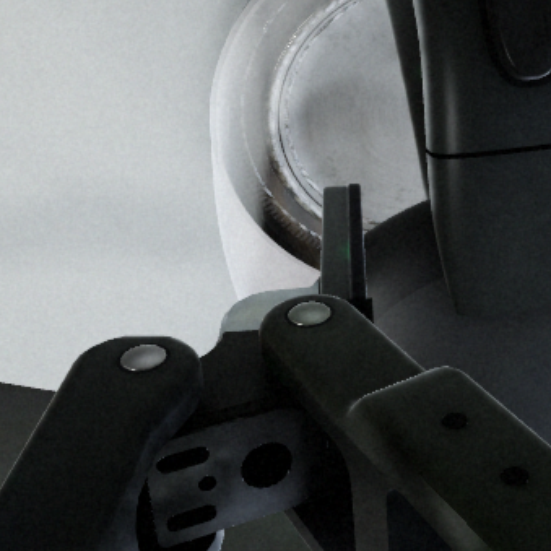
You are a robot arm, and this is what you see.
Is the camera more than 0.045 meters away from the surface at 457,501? Yep.
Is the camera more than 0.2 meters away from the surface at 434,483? Nope.
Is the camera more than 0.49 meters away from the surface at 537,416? Nope.
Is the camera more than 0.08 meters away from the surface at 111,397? Yep.
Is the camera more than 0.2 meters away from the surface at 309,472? Nope.
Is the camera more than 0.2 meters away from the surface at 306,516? Nope.
